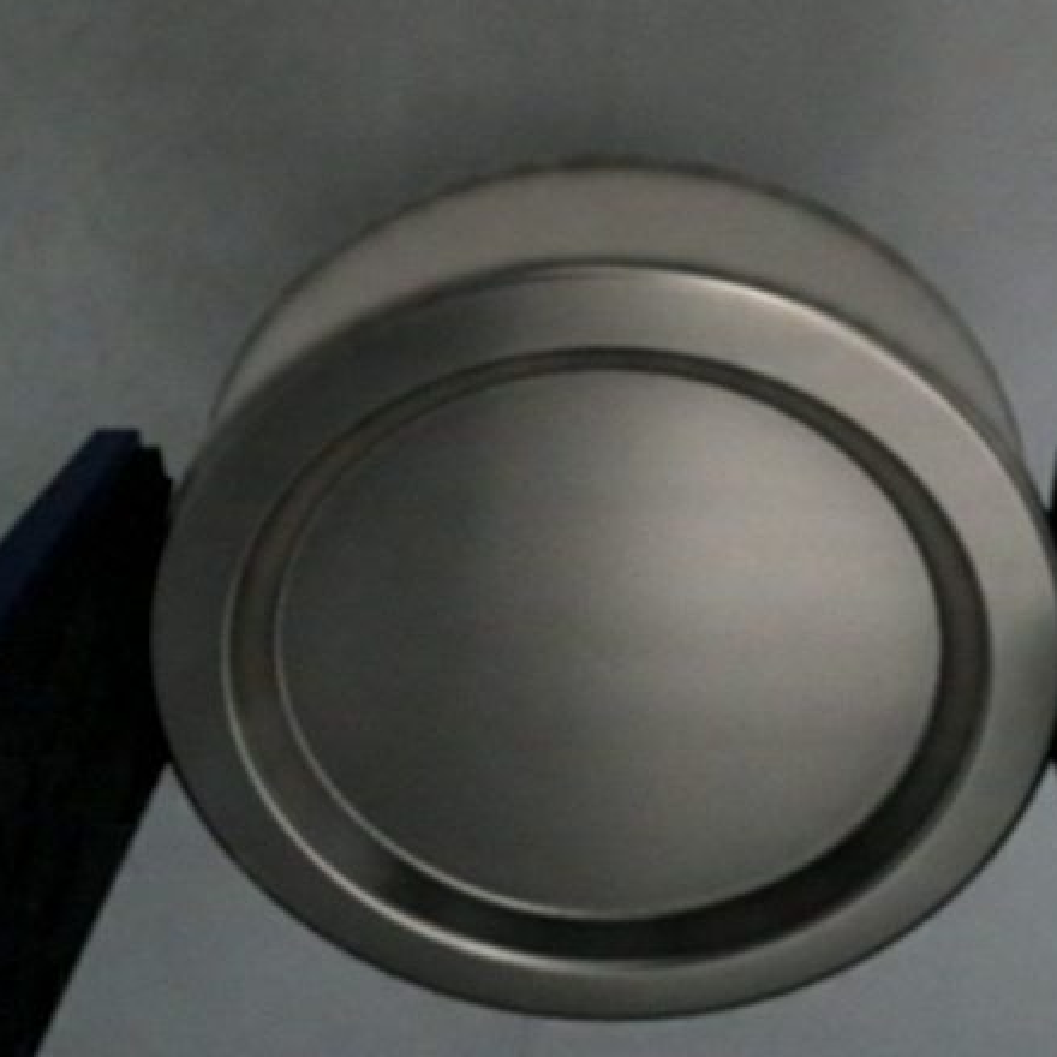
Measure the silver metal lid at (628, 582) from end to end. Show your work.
Real span ≈ 6.8 cm
Edges: (163, 748), (1021, 444)
Span in pixels = √((1021 − 163)² + (748 − 444)²) = 910 px
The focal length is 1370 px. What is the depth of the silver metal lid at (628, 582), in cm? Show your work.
Distance = focal length × real span ÷ span in pixels = 1370 × 6.8 ÷ 910 = 10.2 cm
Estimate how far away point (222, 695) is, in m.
0.104
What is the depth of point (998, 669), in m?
0.103
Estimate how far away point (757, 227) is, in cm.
9.9
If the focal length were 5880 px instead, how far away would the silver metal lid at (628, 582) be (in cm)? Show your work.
Distance = focal length × real span ÷ span in pixels = 5880 × 6.8 ÷ 910 = 43.9 cm
